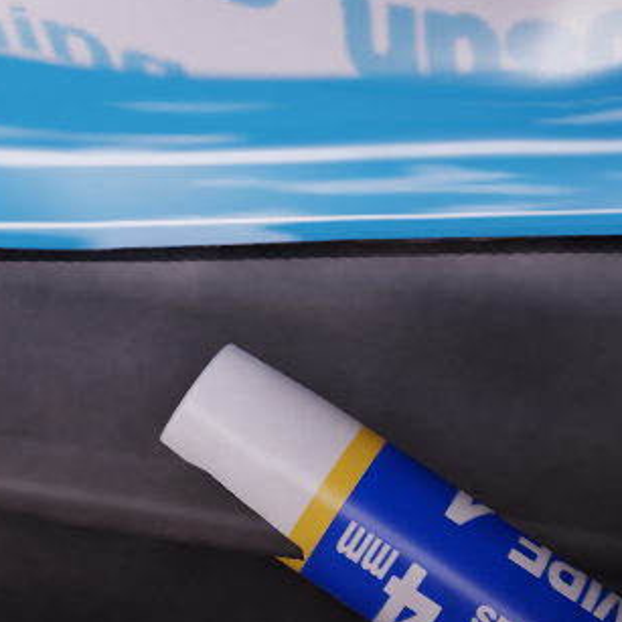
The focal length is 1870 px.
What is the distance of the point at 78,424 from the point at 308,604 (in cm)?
3.5

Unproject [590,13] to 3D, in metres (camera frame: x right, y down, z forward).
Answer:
(0.030, -0.032, 0.202)

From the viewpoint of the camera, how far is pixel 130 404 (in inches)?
8.22

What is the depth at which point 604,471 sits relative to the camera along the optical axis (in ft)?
0.70

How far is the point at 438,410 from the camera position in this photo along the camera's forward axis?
21.4cm

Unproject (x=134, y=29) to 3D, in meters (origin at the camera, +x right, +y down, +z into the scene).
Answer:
(-0.019, -0.030, 0.199)

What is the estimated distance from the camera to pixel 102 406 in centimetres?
20.8

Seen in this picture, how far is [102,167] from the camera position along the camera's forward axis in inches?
7.93

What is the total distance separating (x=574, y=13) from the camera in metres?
0.20

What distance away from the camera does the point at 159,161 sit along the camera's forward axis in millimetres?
202

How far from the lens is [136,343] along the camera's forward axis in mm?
211

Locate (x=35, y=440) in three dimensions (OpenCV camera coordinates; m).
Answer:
(-0.030, 0.014, 0.205)

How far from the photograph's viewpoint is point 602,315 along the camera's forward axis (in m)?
0.22
